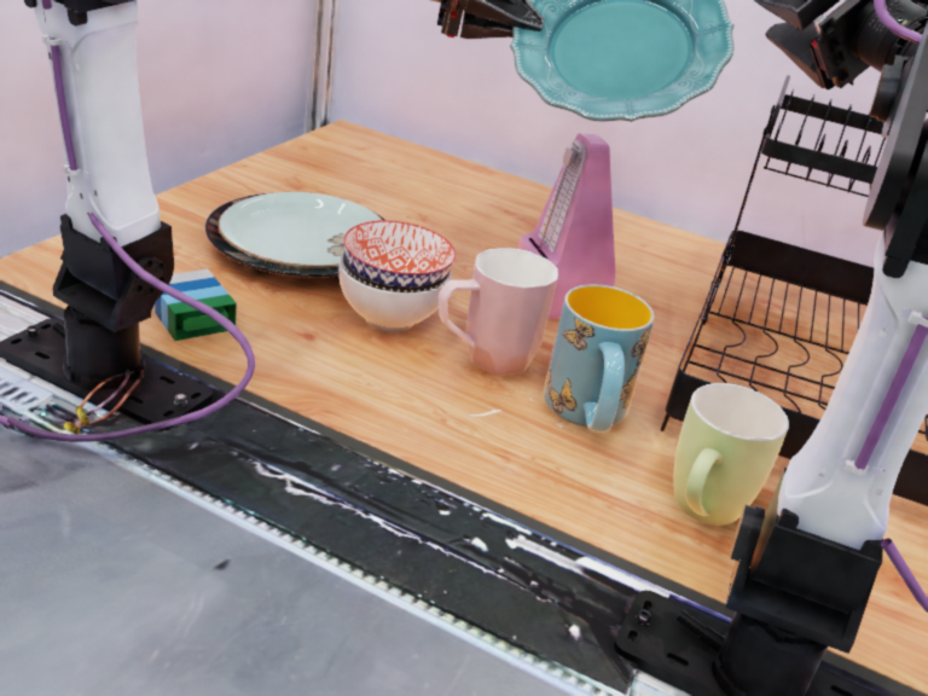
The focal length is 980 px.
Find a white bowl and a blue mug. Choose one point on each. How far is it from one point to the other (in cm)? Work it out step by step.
White bowl: at (367, 300), depth ≈ 98.5 cm
Blue mug: at (589, 348), depth ≈ 88.6 cm
Offset across the image ≈ 21.6 cm
Depth offset = 98.5 − 88.6 = 9.9 cm
Straight-line distance = √(offset across the image² + depth offset²) = √(21.6² + 9.9²) = 23.8 cm
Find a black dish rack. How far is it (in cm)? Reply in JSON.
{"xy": [850, 286], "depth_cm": 121.1}
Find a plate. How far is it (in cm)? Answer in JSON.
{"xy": [286, 220], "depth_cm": 119.5}
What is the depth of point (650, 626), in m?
0.71
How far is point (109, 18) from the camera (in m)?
0.70
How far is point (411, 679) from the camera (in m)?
0.65
